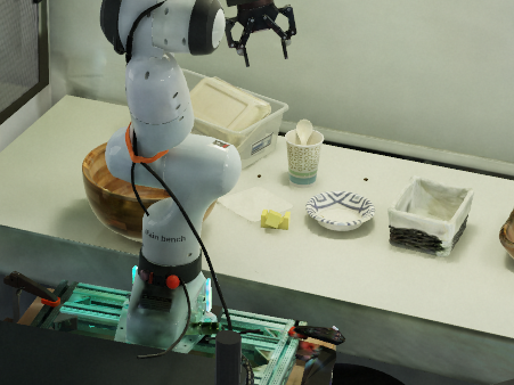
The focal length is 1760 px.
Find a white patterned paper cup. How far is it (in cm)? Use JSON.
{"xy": [296, 157], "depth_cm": 397.7}
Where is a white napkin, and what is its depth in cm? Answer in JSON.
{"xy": [244, 206], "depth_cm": 392.7}
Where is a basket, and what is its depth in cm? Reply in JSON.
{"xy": [429, 220], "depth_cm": 372.4}
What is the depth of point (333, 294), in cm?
360.7
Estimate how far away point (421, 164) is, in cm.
414.0
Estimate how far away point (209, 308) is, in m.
3.39
